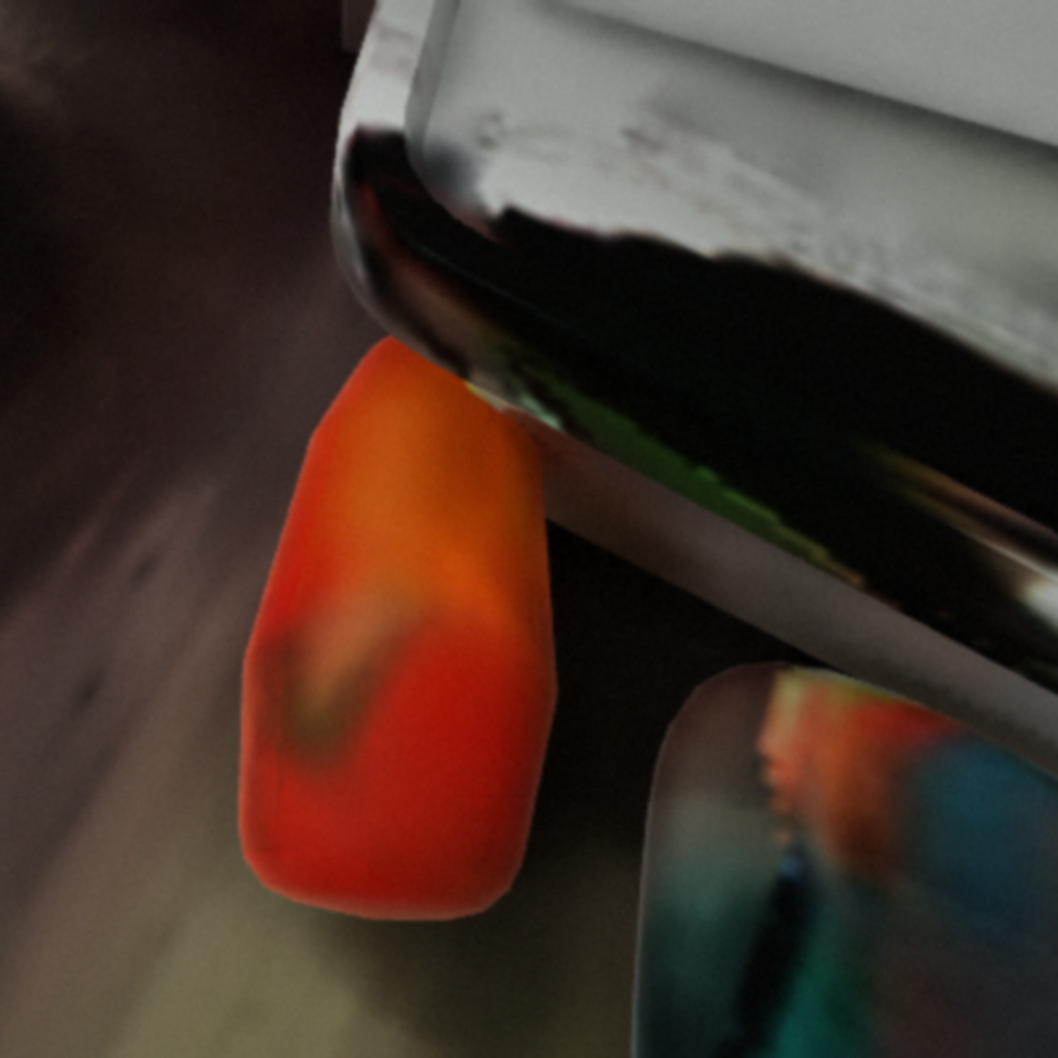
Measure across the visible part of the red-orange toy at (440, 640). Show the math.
Real size ≈ 3.3 cm
Endpoints: (261, 603), (555, 664)
Size in the image = √((555 - 261)² + (664 - 603)²) = 300 px
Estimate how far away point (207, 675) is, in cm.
14.3
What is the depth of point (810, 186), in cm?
9.3
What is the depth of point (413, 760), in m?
0.10
